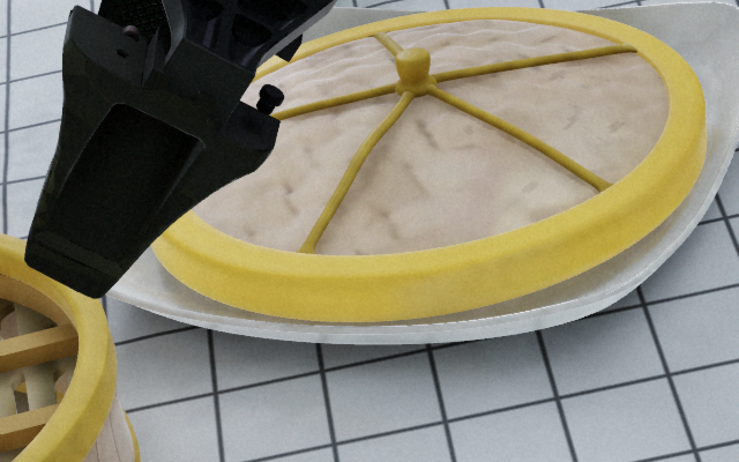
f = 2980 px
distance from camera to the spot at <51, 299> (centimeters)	104.2
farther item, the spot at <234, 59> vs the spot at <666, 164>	spot at <666, 164>
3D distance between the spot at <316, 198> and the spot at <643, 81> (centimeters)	14.3
